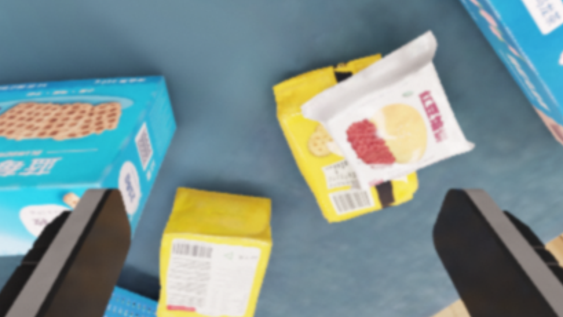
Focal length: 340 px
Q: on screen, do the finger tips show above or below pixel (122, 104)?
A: Below.
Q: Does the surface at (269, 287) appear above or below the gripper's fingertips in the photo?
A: Below.
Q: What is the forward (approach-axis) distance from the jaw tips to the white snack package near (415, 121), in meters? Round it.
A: 0.12 m forward.
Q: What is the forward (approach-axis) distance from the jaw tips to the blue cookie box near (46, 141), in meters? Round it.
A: 0.11 m forward.
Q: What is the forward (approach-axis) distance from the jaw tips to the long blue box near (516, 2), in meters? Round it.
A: 0.15 m forward.
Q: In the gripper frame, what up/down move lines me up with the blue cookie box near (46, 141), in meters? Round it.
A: 0.06 m down.
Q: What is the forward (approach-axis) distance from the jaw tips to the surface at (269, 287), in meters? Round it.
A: 0.20 m forward.
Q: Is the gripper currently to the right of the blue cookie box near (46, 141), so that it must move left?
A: Yes.
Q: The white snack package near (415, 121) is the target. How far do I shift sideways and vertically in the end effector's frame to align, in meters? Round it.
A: 0.10 m right, 0.05 m down.
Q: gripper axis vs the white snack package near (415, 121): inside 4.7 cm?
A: No.
